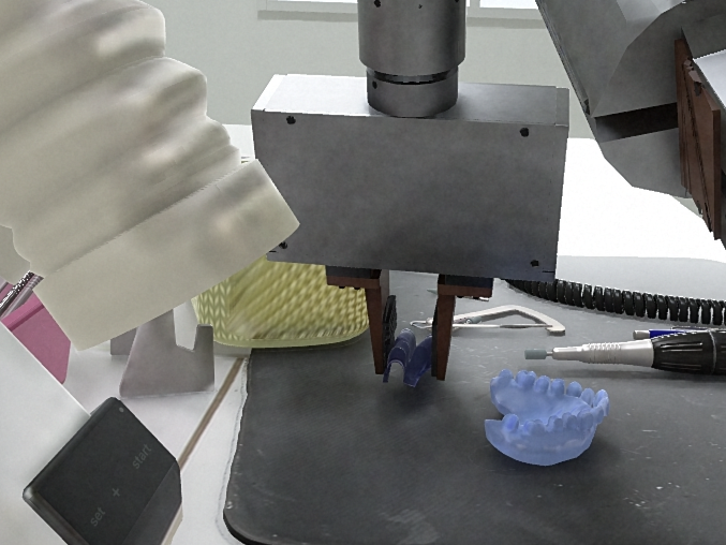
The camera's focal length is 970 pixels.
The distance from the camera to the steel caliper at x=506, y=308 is 68.5 centimeters.
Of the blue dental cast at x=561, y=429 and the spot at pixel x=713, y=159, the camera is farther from the blue dental cast at x=561, y=429.
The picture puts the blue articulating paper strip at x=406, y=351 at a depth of 52.3 centimeters.
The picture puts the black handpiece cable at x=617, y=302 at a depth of 68.5 centimeters.
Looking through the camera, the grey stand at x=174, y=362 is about 52.3 centimeters away.
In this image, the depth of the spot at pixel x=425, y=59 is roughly 41.4 centimeters.
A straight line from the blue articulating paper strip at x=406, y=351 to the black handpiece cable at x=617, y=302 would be 22.6 centimeters long.
